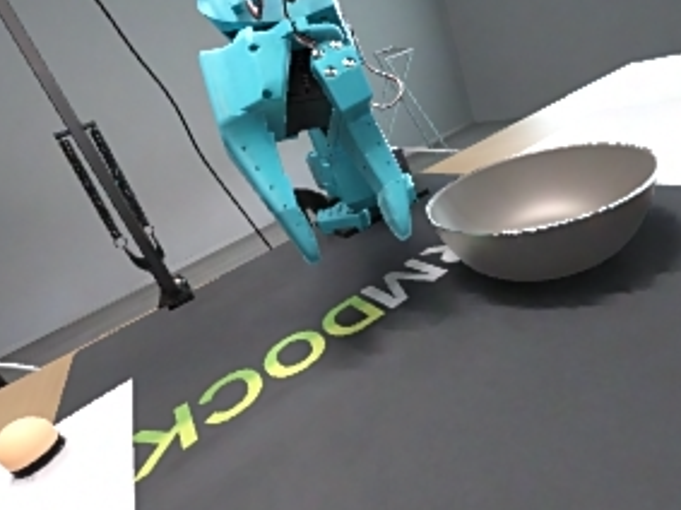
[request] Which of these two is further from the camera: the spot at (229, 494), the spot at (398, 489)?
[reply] the spot at (229, 494)
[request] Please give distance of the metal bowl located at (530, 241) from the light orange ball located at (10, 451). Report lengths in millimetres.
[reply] ~278mm
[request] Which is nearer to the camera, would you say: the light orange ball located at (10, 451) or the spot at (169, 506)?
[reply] the spot at (169, 506)
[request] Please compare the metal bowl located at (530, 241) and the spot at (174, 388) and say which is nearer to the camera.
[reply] the metal bowl located at (530, 241)
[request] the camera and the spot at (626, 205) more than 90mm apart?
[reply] yes
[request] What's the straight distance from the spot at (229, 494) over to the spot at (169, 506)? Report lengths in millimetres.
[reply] ~28mm
